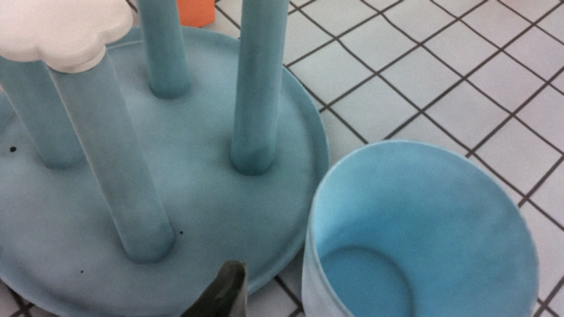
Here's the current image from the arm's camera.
### What distance separates pixel (468, 70) from the camera, in centimeters?
30.2 cm

### Going by depth from the camera, is pixel (204, 175) the nearer one relative to pixel (358, 152)?
No

### Which is more close to camera, pixel (306, 306) or pixel (481, 106)?
Pixel (306, 306)

### What's the camera depth reading for pixel (419, 167), in centimeters?
17.0 cm

### If I'm looking through this camera, how far away is pixel (252, 262), in centimeters?
21.1 cm

